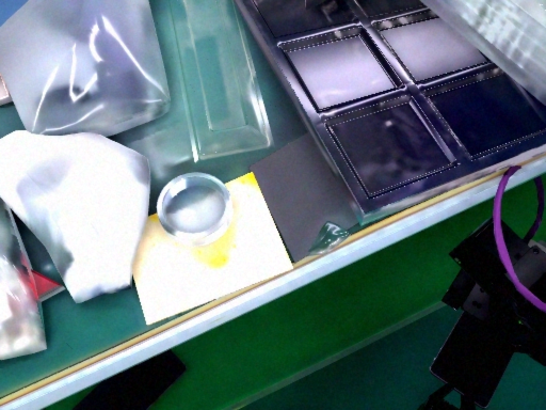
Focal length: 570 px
camera range to the grey sheet at [289, 175]: 53.7cm.
3D dist the surface at [363, 280] to the grey sheet at [289, 175]: 49.2cm.
depth at the pale sheet at [195, 278]: 49.1cm.
the surface at [466, 169] depth estimate: 52.3cm.
viewer distance to the surface at [83, 239]: 46.4cm.
the surface at [363, 280] z-depth: 98.2cm.
